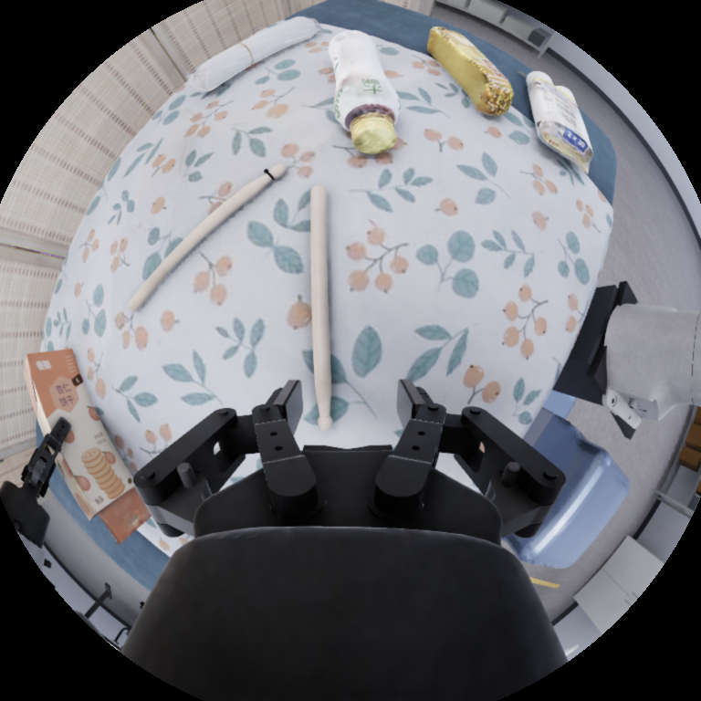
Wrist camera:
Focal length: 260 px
(1) What's the z-distance of the golden biscuit pack at (492, 89) from the camera in meters? Roughly is fine.
Solution: 0.17
(2) Let me check the distance from the golden biscuit pack at (492, 89) to the biscuit box at (126, 511). (in meters) Roughly is fine.
Solution: 0.72
(3) Between point (109, 336) and the white bottle at (357, 78), which is further from where the shot was taken?
Solution: point (109, 336)
(4) How far does the camera sit from the biscuit box at (126, 511) in meters? Roughly is fine.
Solution: 0.21
(5) Checking: how far is the wooden stick at (319, 347) from my camera right now in meters? Roughly is fine.
Solution: 0.23
